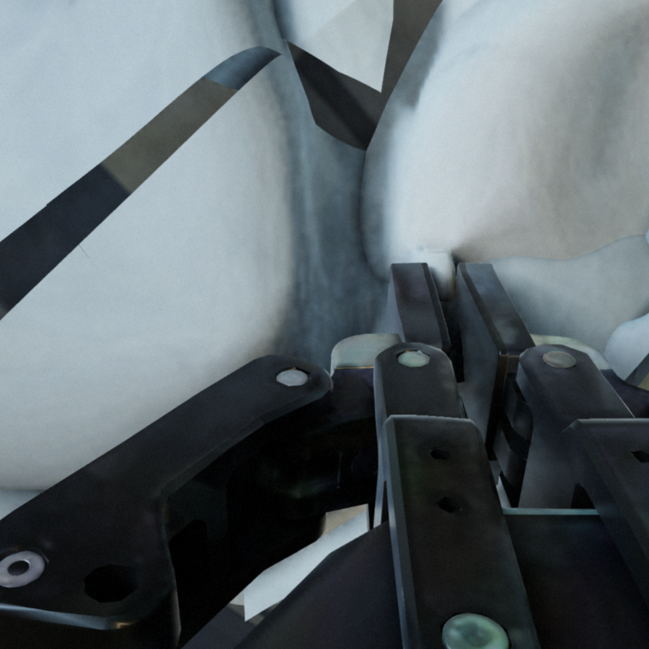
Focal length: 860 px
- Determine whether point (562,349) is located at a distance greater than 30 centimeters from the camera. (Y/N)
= N.
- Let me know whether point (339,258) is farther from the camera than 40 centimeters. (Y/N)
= N.
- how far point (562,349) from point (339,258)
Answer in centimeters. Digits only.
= 6.8
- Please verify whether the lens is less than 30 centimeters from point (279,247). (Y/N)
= Y.
